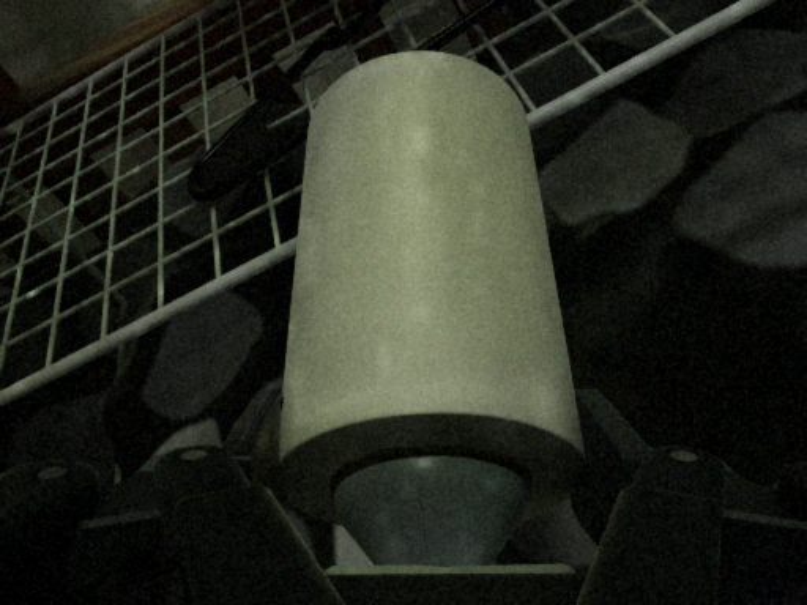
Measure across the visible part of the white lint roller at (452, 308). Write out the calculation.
Real size ≈ 5.6 cm
Edge pixels: (291, 305), (560, 311)
Apparent size = √((560 - 291)² + (311 - 305)²) = 269 px
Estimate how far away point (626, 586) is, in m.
0.069
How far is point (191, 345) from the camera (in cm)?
49.7
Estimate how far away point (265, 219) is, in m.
0.508
